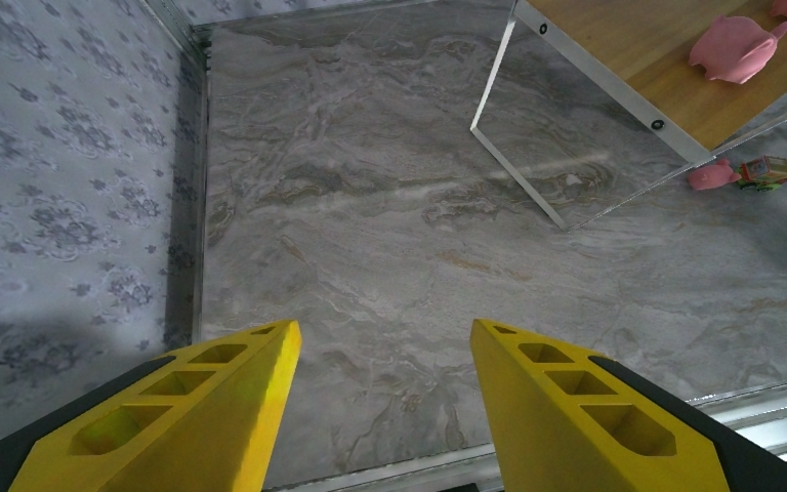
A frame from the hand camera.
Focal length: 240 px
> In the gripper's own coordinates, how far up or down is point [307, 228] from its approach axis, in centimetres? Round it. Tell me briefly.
Shift 6 centimetres down.
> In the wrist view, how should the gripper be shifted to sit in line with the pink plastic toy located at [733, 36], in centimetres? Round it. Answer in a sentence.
In the plane at right angles to the fingers, the tool must move to align with the pink plastic toy located at [733, 36] by 24 centimetres right and 13 centimetres up.
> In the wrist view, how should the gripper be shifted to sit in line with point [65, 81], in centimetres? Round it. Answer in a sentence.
In the plane at right angles to the fingers, the tool must move to align with point [65, 81] by 34 centimetres left and 11 centimetres up.
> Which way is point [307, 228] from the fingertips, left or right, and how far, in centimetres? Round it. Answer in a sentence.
The lateral offset of point [307, 228] from the gripper fingertips is 11 centimetres left.
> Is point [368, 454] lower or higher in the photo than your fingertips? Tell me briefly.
Point [368, 454] is lower in the photo.
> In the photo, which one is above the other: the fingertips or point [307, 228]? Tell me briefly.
Point [307, 228] appears above the fingertips in the photo.
